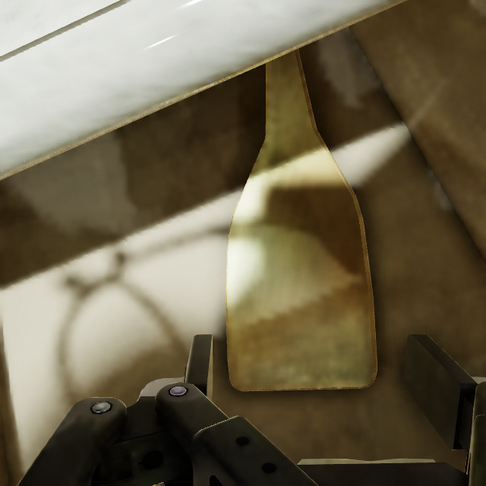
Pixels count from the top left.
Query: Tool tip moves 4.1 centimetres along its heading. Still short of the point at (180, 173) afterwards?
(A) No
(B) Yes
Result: (B) Yes
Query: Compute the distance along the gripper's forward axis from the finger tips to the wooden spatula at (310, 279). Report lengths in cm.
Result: 1.6 centimetres.
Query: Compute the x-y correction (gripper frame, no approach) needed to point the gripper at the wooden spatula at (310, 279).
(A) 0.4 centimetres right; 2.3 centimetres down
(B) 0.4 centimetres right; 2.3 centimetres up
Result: (B) 0.4 centimetres right; 2.3 centimetres up
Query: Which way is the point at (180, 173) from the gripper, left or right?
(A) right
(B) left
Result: (B) left
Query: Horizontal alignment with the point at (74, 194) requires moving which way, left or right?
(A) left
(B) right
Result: (A) left
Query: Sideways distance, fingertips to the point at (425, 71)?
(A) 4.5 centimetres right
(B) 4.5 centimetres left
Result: (A) 4.5 centimetres right
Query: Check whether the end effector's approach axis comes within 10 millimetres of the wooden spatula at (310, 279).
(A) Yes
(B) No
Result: (B) No
